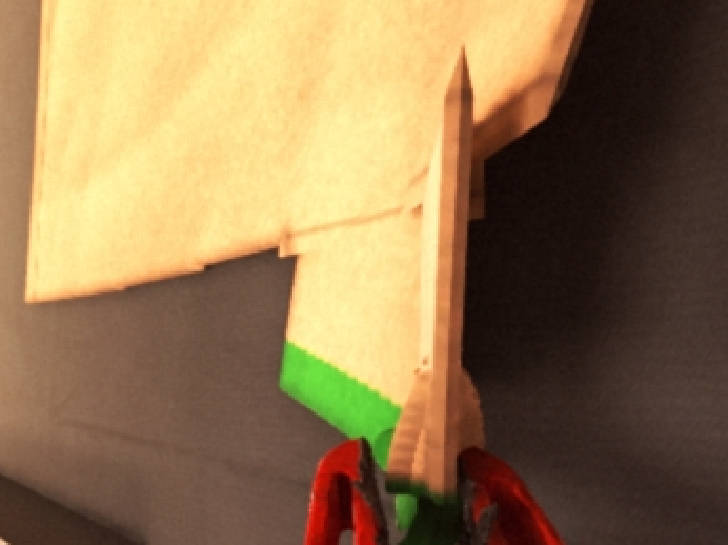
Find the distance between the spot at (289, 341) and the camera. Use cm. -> Depth: 17.5cm.
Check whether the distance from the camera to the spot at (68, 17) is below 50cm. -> yep
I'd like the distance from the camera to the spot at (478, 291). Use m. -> 0.141m, roughly.
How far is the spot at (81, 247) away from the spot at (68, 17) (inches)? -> About 6.2in apart.
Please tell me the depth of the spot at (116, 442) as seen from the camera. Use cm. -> Around 26.5cm.
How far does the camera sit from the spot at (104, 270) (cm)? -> 27.7cm.
